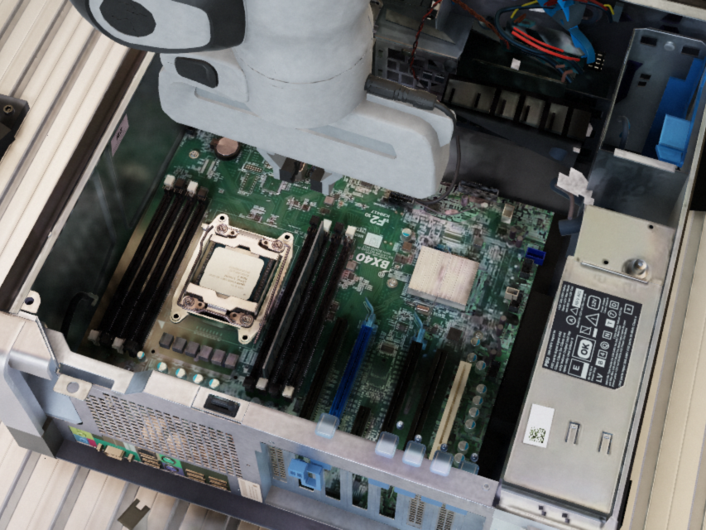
Please report the distance between the lens and the cpu at [228, 277]. I need it in millimeters.

928 mm

Distance of the surface at [460, 74] from the lens, in millimeters?

942 mm

Who is nearer to the camera, the surface at [452, 40] or the surface at [350, 494]?

The surface at [350, 494]

Give me the range from the camera to the ram stick at [300, 283]. I need it in millimeters.

903 mm

What's the depth of the surface at [334, 376] in this frame, in millimeters?

896 mm

How far off is the ram stick at [300, 283] from the cpu at [228, 277], in millimeters?

63 mm

What's the depth of the surface at [252, 246] in this frame, in millimeters?

941 mm

From the camera's point of view, which is nearer: the surface at [505, 157] or the surface at [672, 165]?

The surface at [672, 165]

